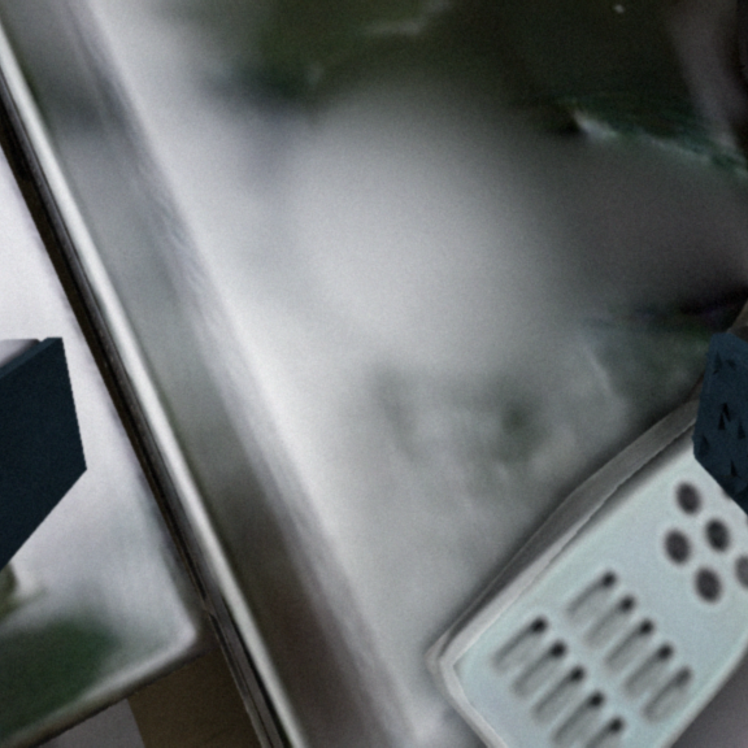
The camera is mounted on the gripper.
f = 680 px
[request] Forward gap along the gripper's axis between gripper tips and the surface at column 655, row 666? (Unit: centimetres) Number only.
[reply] 4.9
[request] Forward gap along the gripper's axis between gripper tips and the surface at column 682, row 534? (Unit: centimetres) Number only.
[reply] 6.9
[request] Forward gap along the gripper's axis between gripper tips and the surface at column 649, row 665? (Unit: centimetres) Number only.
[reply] 4.9
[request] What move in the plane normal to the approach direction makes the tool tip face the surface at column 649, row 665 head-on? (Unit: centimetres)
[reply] right by 6.7 / down by 9.1
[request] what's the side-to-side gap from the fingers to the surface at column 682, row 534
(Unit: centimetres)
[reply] right by 8.0
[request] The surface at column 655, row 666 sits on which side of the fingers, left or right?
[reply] right
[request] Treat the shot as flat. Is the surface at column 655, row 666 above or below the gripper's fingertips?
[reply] below
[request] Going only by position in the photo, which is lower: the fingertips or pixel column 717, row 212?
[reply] the fingertips
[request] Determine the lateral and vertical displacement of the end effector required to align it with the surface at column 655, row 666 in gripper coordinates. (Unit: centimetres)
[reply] right by 6.9 / down by 9.1
